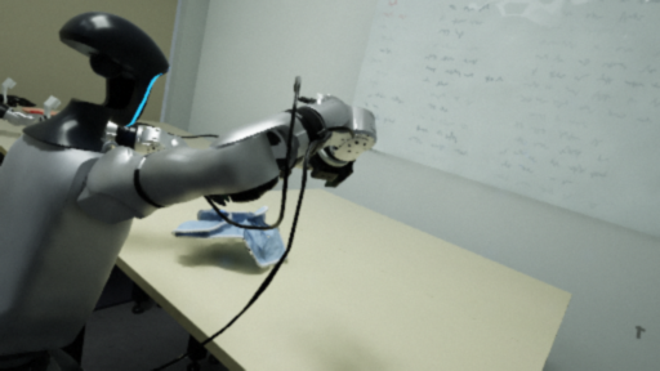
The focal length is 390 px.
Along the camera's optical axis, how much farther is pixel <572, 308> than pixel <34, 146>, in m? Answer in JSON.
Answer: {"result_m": 1.15}
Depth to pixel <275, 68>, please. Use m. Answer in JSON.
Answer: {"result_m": 2.69}
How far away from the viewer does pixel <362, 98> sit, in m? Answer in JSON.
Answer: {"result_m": 2.27}
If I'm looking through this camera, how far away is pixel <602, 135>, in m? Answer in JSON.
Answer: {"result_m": 1.59}
